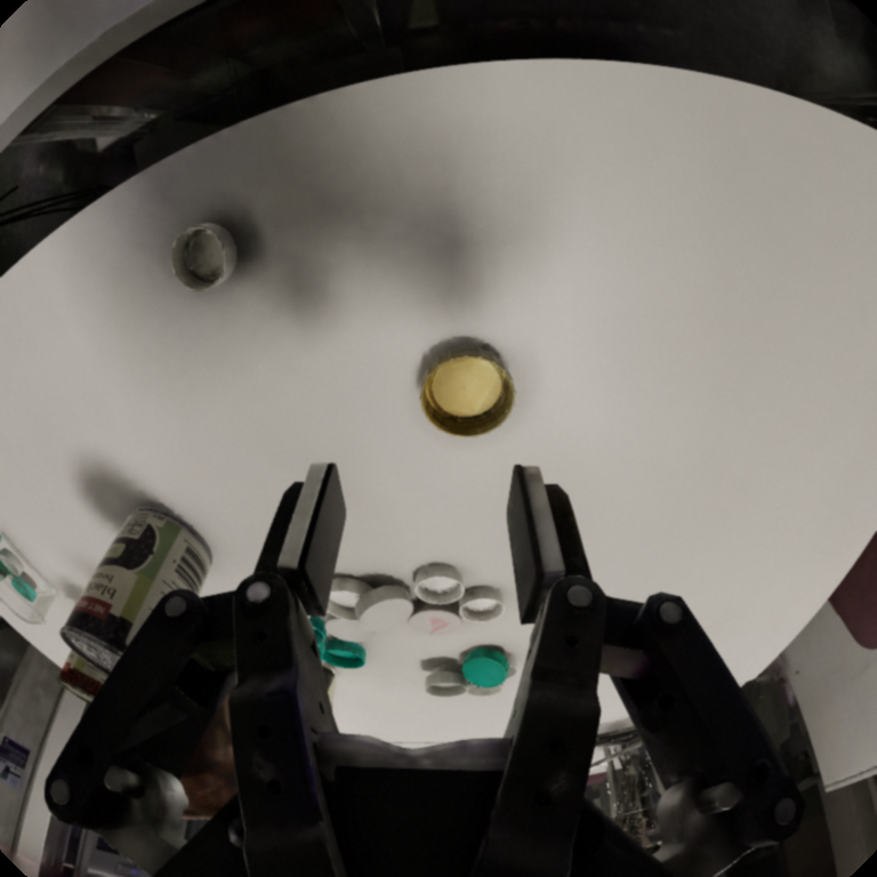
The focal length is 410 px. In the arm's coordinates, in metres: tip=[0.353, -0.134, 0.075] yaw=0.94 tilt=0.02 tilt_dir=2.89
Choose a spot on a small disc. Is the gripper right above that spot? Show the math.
Small disc: at (465, 373)
Where the gripper would land: (430, 372)
Error right in the image ≈ 0.015 m
Error up in the image ≈ 0.000 m
Image right, in the arm's axes = (cos(yaw), sin(yaw)) = (cos(0.94), sin(0.94)) = (0.590, 0.808)
Image up, in the arm's axes = (-sin(yaw), cos(yaw)) = (-0.808, 0.590)
Move = error right × image right + error up × image up = 0.015 × (0.590, 0.808) + 0.000 × (-0.808, 0.590) = (0.009, 0.012) m
Goal = tip + move = (0.353, -0.134) + (0.009, 0.012) = (0.362, -0.122) m
Distance to move = √(0.009² + 0.012²) = 0.015 m
Lined up (within 0.02 m)? 0.015 < 0.02, so yes
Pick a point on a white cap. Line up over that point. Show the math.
White cap: at (493, 602)
Where the gripper would land: (430, 372)
Error right in the image ≈ 0.043 m
Error up in the image ≈ -0.179 m
Image right, in the arm's axes = (cos(yaw), sin(yaw)) = (cos(0.94), sin(0.94)) = (0.590, 0.808)
Image up, in the arm's axes = (-sin(yaw), cos(yaw)) = (-0.808, 0.590)
Move = error right × image right + error up × image up = 0.043 × (0.590, 0.808) + (-0.179) × (-0.808, 0.590) = (0.170, -0.071) m
Goal = tip + move = (0.353, -0.134) + (0.170, -0.071) = (0.523, -0.205) m
Distance to move = √(0.170² + (-0.071)²) = 0.184 m
Lined up already (within 0.02 m)? 0.184 ≥ 0.02, so no
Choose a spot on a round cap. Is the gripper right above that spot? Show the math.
Round cap: at (204, 255)
Where the gripper would land: (430, 372)
Error right in the image ≈ -0.095 m
Error up in the image ≈ 0.061 m
Image right, in the arm's axes = (cos(yaw), sin(yaw)) = (cos(0.94), sin(0.94)) = (0.590, 0.808)
Image up, in the arm's axes = (-sin(yaw), cos(yaw)) = (-0.808, 0.590)
Move = error right × image right + error up × image up = -0.095 × (0.590, 0.808) + 0.061 × (-0.808, 0.590) = (-0.105, -0.041) m
Goal = tip + move = (0.353, -0.134) + (-0.105, -0.041) = (0.248, -0.175) m
Distance to move = √((-0.105)² + (-0.041)²) = 0.113 m
Lined up (within 0.02 m)? 0.113 ≥ 0.02, so no
